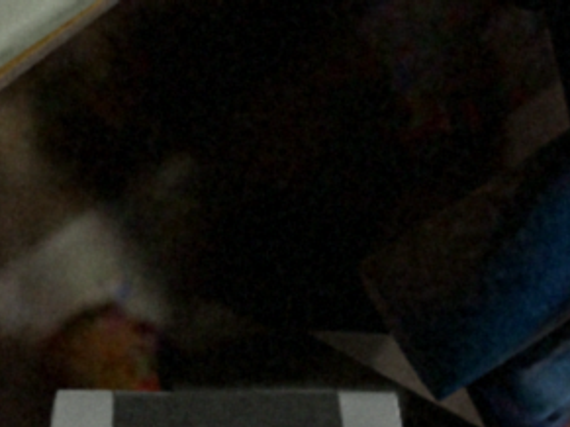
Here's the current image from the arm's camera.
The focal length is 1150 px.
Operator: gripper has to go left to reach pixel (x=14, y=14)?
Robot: Yes
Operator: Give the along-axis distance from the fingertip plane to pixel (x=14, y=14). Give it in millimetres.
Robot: 155
